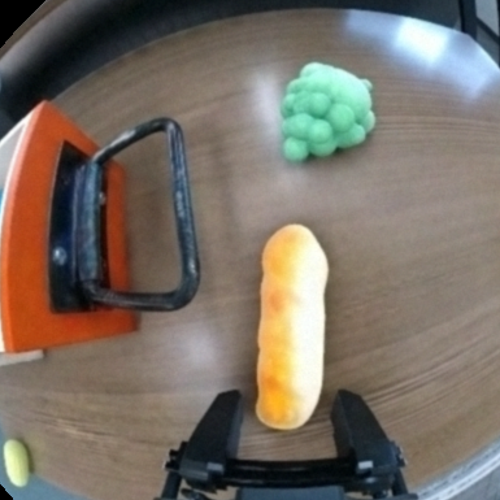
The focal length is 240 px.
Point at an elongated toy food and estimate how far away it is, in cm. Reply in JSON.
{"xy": [285, 391], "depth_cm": 9.6}
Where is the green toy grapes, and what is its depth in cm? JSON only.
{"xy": [343, 107], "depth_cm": 10.9}
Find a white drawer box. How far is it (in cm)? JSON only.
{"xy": [69, 285], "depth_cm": 7.9}
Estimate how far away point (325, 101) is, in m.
0.107
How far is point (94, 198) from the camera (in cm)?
9.3
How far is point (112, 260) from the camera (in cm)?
11.8
